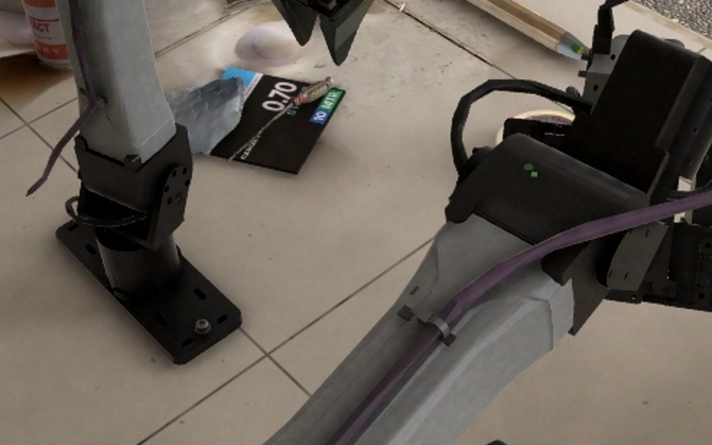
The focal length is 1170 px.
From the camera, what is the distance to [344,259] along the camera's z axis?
102.9 cm

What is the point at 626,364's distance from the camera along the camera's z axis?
0.934m

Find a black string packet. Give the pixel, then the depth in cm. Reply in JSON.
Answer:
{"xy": [283, 136], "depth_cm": 113.9}

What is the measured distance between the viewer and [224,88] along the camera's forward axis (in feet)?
3.835

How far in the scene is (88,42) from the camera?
83.3cm

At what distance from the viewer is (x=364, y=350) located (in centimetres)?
49.5

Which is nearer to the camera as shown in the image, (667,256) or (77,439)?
(667,256)

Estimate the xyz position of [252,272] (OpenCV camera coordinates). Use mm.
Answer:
(-90, 43, 1024)

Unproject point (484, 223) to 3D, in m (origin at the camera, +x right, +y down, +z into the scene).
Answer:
(0.057, 0.000, 0.523)

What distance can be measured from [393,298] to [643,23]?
45.9 centimetres

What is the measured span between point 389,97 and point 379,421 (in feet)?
2.413

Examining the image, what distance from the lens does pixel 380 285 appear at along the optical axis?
1006mm

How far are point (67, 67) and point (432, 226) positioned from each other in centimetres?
45.3

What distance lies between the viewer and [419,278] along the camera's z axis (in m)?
0.514

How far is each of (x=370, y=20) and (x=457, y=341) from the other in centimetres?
82.7

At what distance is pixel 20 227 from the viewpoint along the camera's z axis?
3.539 ft

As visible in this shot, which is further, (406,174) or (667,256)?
(406,174)

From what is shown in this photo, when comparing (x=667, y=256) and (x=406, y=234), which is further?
(x=406, y=234)
